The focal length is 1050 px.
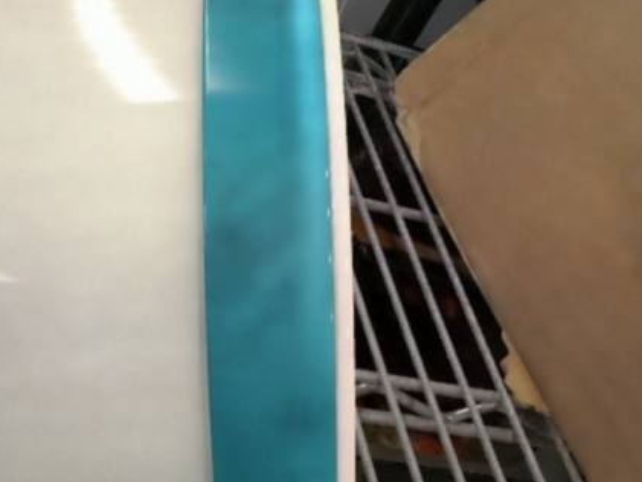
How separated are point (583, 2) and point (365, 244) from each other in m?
0.58

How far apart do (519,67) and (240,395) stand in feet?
1.40

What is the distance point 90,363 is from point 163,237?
0.02m

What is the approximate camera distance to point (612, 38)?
1.662 ft

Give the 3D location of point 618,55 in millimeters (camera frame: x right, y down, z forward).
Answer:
(138, -87, 500)

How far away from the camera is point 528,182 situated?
1.650 feet

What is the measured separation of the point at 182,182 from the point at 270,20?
27mm

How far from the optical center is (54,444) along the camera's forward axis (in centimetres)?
14.0

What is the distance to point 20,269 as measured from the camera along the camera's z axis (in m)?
0.14

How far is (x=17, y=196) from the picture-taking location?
0.14 meters

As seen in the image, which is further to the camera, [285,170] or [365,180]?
[365,180]

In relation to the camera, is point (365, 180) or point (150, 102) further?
point (365, 180)

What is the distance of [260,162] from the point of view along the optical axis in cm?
13.7

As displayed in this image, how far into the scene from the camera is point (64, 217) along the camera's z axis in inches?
5.39

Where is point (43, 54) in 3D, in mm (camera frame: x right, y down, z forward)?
(-39, -26, 146)

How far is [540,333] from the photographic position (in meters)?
0.47

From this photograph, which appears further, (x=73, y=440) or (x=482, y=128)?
(x=482, y=128)
